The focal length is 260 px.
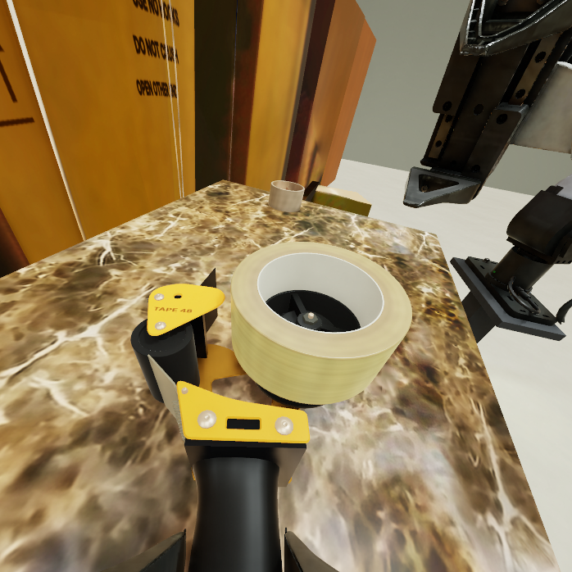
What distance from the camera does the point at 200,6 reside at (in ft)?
3.973

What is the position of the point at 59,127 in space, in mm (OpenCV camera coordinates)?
(-476, -312, 544)

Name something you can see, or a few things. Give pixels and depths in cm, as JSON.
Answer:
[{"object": "empty tape core", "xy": [293, 197], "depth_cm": 67.2}, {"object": "pale yellow tape roll", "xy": [318, 359], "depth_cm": 12.4}]

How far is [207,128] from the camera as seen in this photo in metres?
1.409

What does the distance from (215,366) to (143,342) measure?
0.234 ft

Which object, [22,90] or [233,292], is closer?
[233,292]

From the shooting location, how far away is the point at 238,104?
1.354 meters

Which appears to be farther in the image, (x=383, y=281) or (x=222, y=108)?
(x=222, y=108)

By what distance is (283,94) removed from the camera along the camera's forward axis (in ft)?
5.586

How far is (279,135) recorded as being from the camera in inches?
71.68

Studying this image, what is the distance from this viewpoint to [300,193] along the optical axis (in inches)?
26.74

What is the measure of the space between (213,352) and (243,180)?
144.3 centimetres

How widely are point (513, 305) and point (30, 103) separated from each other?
3.011 ft

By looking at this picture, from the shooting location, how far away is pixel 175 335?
0.498 ft

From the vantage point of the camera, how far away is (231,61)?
128.4 centimetres

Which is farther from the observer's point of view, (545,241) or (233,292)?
(545,241)

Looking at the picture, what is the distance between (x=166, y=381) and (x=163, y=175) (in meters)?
0.918

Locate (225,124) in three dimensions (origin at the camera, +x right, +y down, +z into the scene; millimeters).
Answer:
(-326, -746, 1395)
